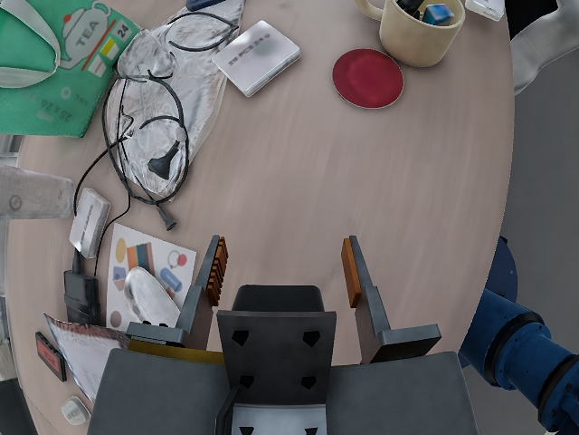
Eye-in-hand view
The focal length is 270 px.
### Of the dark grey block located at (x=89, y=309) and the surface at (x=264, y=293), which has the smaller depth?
The surface at (x=264, y=293).

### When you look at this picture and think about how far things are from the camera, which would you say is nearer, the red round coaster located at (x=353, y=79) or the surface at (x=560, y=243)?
The red round coaster located at (x=353, y=79).

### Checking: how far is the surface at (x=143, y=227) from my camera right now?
Roughly 33.8 centimetres.

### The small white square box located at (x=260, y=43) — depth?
Roughly 29.6 centimetres.

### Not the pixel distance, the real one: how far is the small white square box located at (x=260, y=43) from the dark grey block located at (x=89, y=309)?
Roughly 46.9 centimetres.

